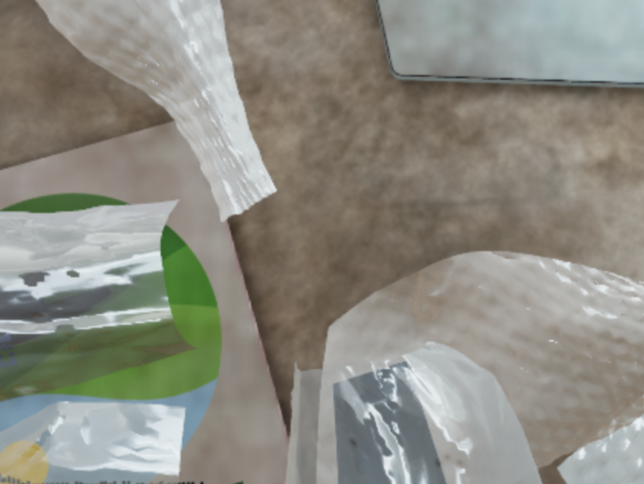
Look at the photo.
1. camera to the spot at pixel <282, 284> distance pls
9.6 in
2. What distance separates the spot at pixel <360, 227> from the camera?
9.8 in
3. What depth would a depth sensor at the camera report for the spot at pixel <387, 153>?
10.1 in
